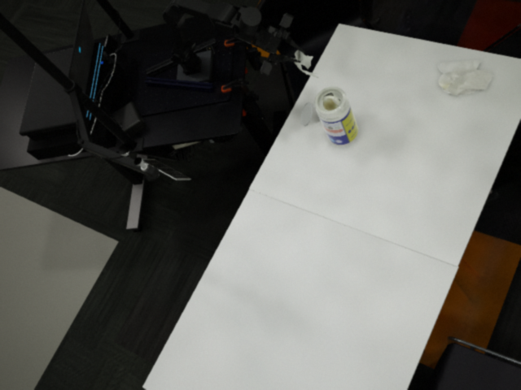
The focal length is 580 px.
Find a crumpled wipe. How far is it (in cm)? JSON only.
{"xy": [461, 82], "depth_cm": 194.3}
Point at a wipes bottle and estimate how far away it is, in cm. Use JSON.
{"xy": [336, 127], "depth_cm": 189.9}
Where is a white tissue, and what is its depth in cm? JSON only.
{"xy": [308, 60], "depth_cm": 179.0}
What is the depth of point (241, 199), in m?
2.926
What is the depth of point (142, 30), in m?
2.476
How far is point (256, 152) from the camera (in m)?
3.016
